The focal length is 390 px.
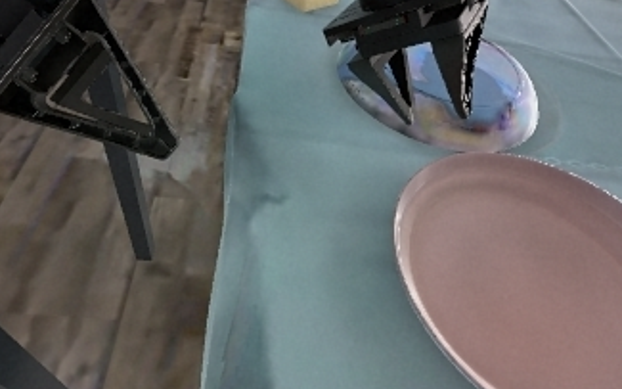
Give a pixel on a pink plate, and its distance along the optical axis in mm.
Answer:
[525, 280], 340 mm

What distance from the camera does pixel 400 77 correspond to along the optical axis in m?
0.327

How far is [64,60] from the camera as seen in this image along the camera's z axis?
0.535 feet

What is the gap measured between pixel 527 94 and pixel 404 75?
230 mm

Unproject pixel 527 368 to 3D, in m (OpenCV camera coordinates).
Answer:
(0.147, 0.121, 0.291)

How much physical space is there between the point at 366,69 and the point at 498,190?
200 millimetres

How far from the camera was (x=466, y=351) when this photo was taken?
0.947 feet

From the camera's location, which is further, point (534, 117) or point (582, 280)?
point (534, 117)

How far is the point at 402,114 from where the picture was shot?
12.61 inches

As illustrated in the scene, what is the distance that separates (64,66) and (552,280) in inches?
14.84

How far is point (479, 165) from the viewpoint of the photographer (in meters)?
0.396

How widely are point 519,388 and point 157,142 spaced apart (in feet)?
0.921

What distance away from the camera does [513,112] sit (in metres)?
0.454

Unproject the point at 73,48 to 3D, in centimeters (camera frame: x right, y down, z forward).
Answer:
(-10.6, -6.4, 16.4)

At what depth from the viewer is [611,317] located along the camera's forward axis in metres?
0.334

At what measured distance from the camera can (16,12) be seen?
0.153m
